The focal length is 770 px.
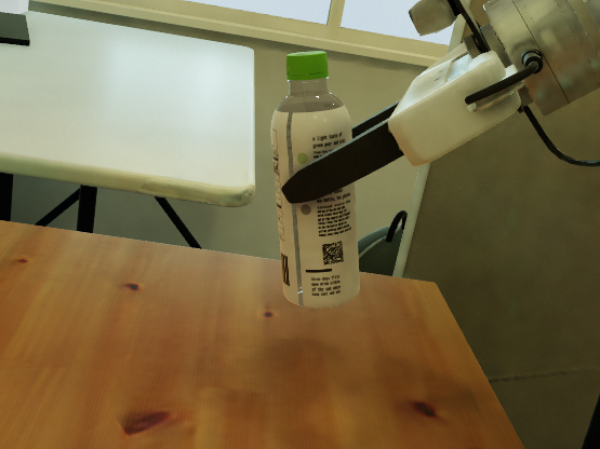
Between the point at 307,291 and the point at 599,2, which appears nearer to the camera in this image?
the point at 599,2

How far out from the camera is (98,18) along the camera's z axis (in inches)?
88.44

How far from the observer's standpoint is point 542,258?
1099 mm

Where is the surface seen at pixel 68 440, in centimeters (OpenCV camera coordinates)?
(-14.0, 13.1, 46.5)

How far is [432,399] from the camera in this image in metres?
0.588

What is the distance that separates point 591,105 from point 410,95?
23.19 inches

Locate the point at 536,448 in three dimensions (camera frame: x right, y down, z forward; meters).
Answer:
(0.347, 0.329, 1.148)

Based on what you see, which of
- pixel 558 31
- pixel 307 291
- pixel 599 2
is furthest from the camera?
pixel 307 291

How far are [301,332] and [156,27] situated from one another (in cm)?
180.5

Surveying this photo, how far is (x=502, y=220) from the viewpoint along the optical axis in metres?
1.133

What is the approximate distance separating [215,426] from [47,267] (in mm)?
259

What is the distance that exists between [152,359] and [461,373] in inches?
9.83

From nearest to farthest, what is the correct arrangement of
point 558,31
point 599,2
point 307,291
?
point 599,2 < point 558,31 < point 307,291

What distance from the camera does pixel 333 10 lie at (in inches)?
91.72

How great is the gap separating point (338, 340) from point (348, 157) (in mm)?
191

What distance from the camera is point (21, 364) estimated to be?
1.741ft

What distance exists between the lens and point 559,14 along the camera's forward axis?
480mm

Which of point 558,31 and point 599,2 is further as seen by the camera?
point 558,31

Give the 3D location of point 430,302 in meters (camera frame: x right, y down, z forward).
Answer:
(0.127, 0.076, 0.756)

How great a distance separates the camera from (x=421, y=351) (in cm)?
65.8

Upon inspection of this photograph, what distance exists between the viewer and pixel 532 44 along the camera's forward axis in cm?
48.6

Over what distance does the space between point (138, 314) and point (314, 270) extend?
0.509 feet
